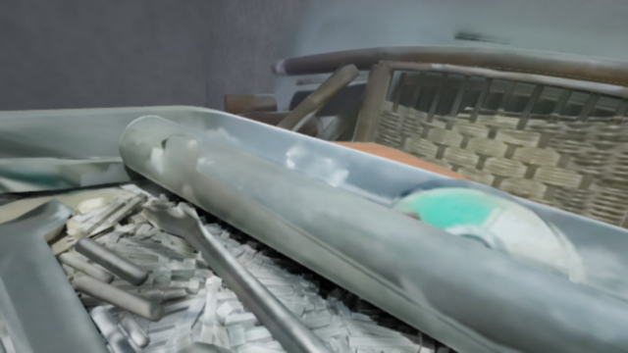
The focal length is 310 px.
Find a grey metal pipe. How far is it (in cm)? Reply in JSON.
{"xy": [557, 314], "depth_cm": 9.3}
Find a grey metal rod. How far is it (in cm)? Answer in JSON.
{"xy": [261, 303], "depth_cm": 11.9}
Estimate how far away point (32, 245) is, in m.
0.12
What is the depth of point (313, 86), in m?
1.52
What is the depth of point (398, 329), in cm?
13.0
